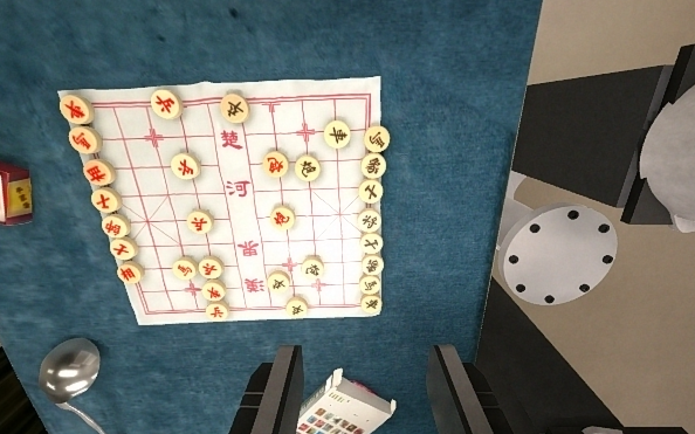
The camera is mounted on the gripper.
Operator: Does the white paper chess board near 136,151 or the silver ladle near 66,374 sit farther from the camera? Reply in plain English.
Robot: That's the silver ladle.
Operator: In three-dimensional space, how far apart are the silver ladle near 66,374 and the white paper chess board near 136,151? Reply in plain English.
Robot: That's roughly 283 millimetres.
Operator: So how far away from us is pixel 554,135 in this picture? Reply in plain English.
Robot: The depth is 409 millimetres.
